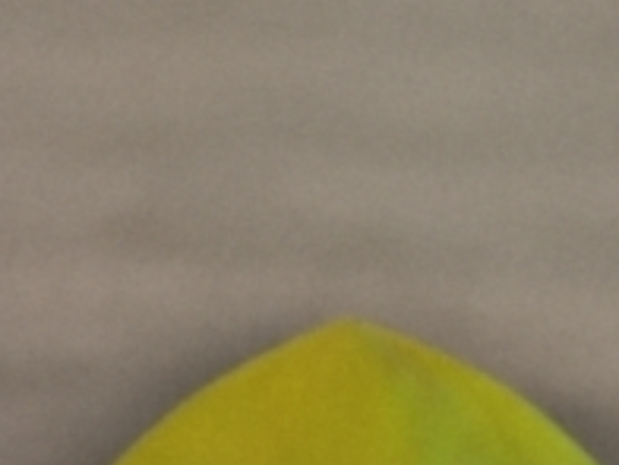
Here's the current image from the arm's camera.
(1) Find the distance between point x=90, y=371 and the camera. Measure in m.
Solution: 0.100 m
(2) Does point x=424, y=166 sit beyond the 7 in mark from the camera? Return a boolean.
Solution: False
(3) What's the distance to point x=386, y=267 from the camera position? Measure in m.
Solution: 0.097 m
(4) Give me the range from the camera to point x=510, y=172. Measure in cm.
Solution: 9.7 cm
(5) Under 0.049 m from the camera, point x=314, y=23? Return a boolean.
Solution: False
